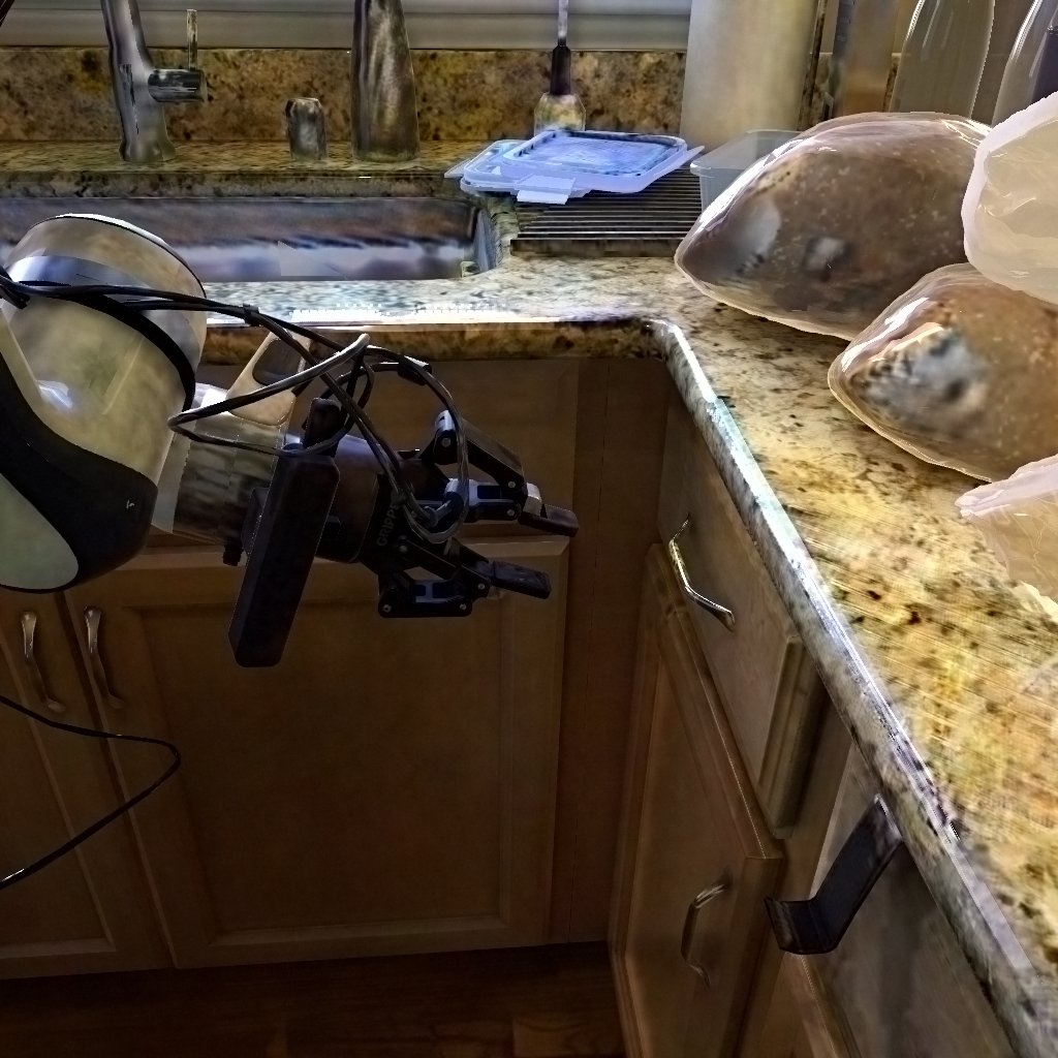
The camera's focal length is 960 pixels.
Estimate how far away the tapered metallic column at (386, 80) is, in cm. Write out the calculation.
Physical span: about 7.1 cm
Edges: (350, 82), (414, 79)
Span in the image = sqrt((414 - 350)^2 + (82 - 79)^2) = 64 px
Distance = focal length * physical span / span in the image = 960 * 7.1 / 64 = 106.5 cm
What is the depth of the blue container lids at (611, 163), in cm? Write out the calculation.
Physical span: about 19.0 cm
Edges: (486, 159), (679, 166)
Span in the image = sqrt((679 - 486)^2 + (166 - 159)^2) = 193 px
Distance = focal length * physical span / span in the image = 960 * 19.0 / 193 = 94.5 cm
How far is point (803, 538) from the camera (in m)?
0.450
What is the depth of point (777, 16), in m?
1.018
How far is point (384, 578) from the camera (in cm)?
59.8
